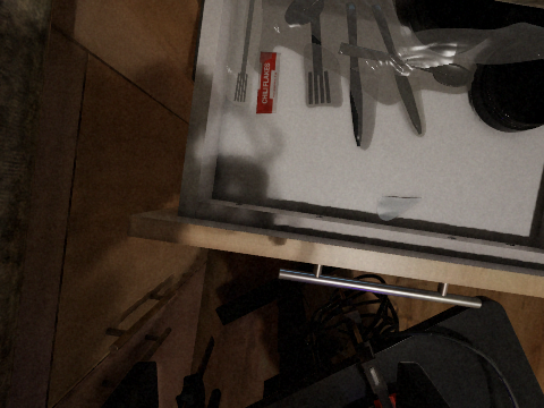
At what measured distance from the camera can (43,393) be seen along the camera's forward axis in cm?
29.4

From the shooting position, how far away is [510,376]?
11.45 inches

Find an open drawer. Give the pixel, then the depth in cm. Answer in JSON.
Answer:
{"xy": [496, 210], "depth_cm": 29.1}

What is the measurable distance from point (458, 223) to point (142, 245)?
46.8 centimetres

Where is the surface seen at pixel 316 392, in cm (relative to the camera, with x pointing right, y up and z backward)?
(5.2, -21.7, -30.0)

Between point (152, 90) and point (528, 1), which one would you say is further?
point (152, 90)

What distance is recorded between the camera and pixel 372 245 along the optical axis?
24.4cm

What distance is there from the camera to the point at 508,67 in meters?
0.28

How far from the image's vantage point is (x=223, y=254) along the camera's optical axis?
104.3 cm

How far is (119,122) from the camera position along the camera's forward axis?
34.7cm

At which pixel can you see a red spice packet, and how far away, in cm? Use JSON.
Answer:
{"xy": [264, 92], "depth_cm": 28.9}

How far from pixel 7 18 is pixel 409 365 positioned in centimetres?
29.4

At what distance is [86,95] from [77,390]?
36.6 cm

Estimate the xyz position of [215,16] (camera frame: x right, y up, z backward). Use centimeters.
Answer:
(-5.0, 16.8, -23.8)

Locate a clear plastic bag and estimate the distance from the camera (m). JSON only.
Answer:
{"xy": [430, 54], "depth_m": 0.260}

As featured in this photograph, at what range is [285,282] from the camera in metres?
0.89

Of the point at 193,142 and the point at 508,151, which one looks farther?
the point at 508,151

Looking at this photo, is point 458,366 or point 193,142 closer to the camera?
point 193,142

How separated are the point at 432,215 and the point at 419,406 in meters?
0.26

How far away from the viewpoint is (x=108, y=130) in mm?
328
